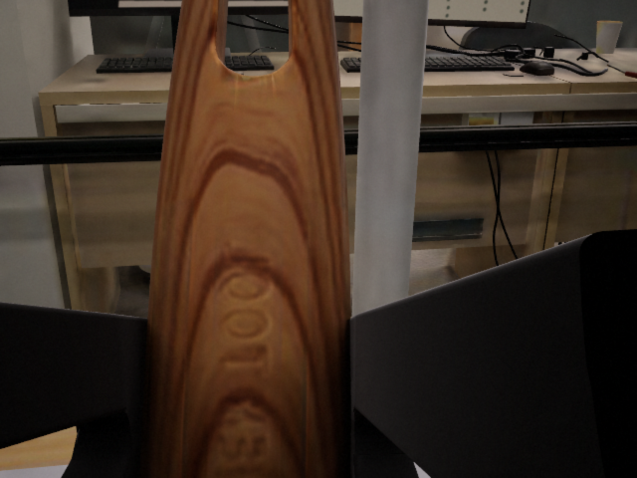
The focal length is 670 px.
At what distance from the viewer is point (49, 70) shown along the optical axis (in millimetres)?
1526

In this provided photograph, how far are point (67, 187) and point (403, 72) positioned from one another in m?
1.422

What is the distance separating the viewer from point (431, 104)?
58.96 inches

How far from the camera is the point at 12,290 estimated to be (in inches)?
59.89

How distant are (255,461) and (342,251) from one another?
25 millimetres

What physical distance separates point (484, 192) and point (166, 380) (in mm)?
1660

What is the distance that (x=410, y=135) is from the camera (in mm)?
197

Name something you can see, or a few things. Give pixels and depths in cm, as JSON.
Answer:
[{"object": "white utensil stand", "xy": [387, 228], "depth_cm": 20.7}]

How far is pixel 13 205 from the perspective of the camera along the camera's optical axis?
1448mm

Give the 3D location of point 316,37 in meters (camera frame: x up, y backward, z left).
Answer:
(0.024, -0.081, 0.000)

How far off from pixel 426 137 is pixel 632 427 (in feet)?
3.974

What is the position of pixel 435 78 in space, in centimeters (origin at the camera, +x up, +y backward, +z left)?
(38.0, -157.7, -27.6)

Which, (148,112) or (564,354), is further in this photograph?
(148,112)

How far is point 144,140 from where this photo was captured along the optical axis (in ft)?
3.767

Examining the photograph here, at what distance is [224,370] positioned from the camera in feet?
0.227

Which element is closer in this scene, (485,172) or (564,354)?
(564,354)

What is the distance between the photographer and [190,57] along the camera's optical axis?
3.13 inches

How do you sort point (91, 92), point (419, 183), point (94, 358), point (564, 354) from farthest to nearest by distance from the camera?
point (419, 183), point (91, 92), point (94, 358), point (564, 354)
